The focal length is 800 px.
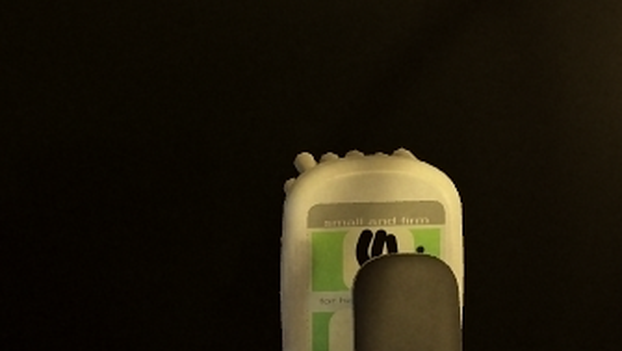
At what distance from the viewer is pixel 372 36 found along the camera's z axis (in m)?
0.250

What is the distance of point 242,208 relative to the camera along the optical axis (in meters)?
0.255

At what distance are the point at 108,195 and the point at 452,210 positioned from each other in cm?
12.4

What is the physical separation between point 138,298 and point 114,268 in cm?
1.3

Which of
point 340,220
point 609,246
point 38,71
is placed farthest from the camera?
point 609,246

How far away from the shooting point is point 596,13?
25.5 centimetres

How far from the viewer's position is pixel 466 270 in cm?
26.4

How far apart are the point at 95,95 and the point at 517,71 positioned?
0.132 meters

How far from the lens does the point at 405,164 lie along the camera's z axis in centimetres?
16.9

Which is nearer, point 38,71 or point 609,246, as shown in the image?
point 38,71

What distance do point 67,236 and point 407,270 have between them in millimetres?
147

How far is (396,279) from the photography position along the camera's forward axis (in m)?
0.138

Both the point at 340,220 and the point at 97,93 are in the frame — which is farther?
the point at 97,93

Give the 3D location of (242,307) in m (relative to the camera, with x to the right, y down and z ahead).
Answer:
(-0.023, 0.043, 0.260)

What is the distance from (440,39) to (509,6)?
2.3 cm

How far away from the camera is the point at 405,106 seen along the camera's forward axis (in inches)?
10.02

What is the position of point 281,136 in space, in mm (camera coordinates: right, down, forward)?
(-10, -12, 253)

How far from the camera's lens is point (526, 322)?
0.269 metres

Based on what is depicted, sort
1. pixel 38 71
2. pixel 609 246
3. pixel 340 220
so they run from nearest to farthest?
pixel 340 220
pixel 38 71
pixel 609 246

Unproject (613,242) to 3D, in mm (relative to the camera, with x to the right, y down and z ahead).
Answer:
(98, 22, 267)

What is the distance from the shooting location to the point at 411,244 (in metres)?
0.170

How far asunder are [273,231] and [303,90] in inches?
1.81
